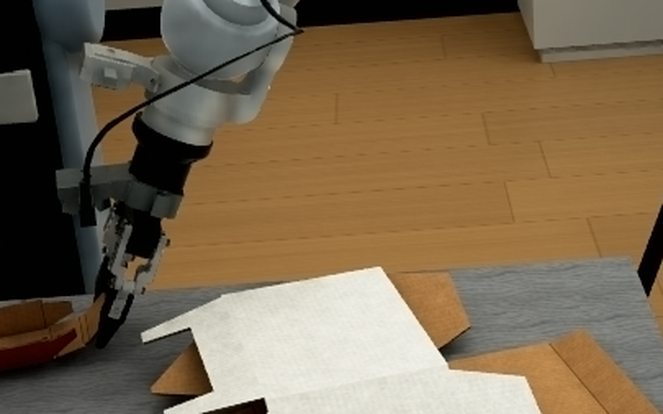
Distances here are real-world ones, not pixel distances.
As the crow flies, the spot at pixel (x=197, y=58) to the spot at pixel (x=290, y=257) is 1.7 m.
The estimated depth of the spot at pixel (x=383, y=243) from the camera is 2.9 m.
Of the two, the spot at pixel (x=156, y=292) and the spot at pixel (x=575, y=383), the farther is the spot at pixel (x=156, y=292).
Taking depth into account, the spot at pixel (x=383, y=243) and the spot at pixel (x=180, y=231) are 0.4 m apart.
